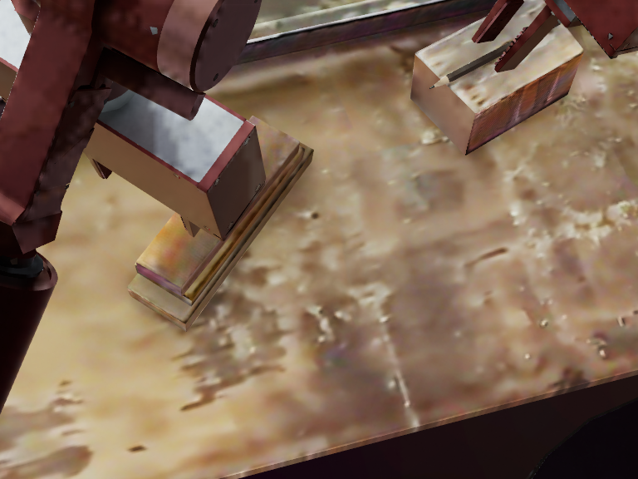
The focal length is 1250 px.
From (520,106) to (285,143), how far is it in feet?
0.638

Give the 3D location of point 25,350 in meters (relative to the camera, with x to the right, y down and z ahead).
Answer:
(-0.129, 0.049, 0.548)

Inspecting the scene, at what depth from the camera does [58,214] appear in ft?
1.807

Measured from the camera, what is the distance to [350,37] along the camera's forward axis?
1.060 meters

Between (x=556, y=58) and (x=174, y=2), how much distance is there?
56.3 cm

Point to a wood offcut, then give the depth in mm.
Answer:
(212,272), 932 mm

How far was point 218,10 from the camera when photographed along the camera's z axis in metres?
0.472

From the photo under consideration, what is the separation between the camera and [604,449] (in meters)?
1.509

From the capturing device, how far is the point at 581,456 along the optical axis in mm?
1505

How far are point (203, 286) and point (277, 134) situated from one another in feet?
0.430

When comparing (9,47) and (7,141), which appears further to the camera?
(9,47)

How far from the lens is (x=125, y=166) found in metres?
0.685

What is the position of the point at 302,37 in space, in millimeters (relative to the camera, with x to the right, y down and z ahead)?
(-13, -168, 1038)

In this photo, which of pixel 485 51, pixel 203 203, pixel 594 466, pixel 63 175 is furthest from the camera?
pixel 594 466

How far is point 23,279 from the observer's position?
53.9 cm

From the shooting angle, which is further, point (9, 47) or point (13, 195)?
point (9, 47)

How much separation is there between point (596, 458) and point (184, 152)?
3.309ft

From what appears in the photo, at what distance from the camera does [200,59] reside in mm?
482

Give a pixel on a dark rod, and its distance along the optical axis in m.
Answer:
(493,54), 0.972 m
